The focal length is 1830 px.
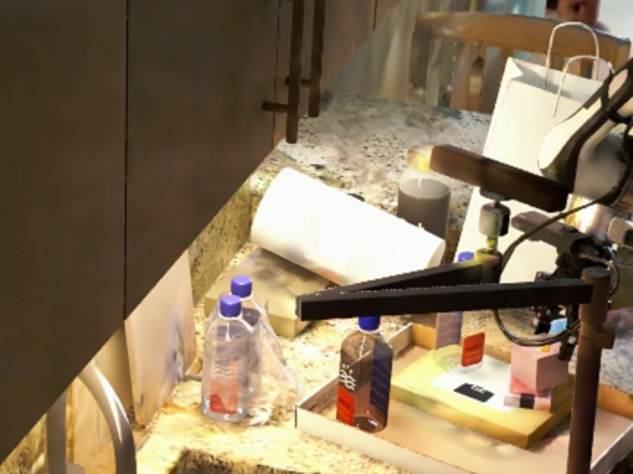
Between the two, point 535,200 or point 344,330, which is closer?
point 535,200

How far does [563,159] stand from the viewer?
2.410 m

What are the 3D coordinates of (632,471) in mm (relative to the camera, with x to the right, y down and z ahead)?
(435, 324, 2509)

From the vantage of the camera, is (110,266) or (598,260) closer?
(110,266)

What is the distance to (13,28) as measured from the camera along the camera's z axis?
1.251 m

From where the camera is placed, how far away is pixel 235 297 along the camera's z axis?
8.206 feet

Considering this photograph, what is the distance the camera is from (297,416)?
99.43 inches

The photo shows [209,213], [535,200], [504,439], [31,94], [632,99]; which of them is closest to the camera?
[31,94]

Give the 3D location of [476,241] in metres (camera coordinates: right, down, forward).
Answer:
(0.245, 0.007, 2.801)

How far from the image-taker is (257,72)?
72.41 inches

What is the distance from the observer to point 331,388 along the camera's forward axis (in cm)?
259.1

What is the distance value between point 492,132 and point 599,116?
39.6 centimetres

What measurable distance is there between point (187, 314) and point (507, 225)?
756mm

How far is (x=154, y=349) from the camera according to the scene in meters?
2.535

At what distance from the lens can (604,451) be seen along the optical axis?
2525 mm

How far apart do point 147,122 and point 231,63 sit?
222mm

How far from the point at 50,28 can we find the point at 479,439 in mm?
1362
